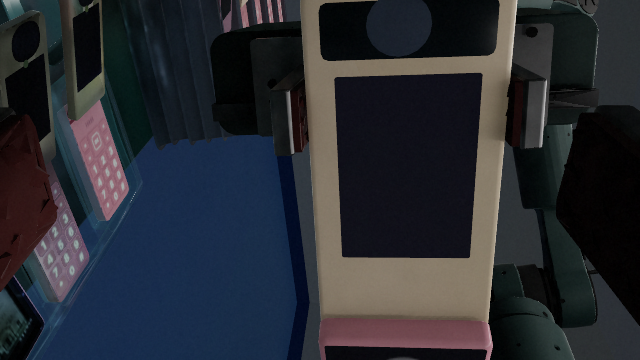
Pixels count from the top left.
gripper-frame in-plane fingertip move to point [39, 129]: Left: 18.2cm, then down: 10.6cm.
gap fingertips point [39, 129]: 33.6cm.
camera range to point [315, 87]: 14.1cm.
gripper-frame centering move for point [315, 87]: Right: 0.1cm, then down: 1.1cm.
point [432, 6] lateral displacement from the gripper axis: Right: 3.0cm.
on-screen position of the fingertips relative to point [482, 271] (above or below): Above.
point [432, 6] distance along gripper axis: 6.6cm.
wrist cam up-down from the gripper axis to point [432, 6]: Up: 1.0cm.
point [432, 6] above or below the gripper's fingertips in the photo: Above.
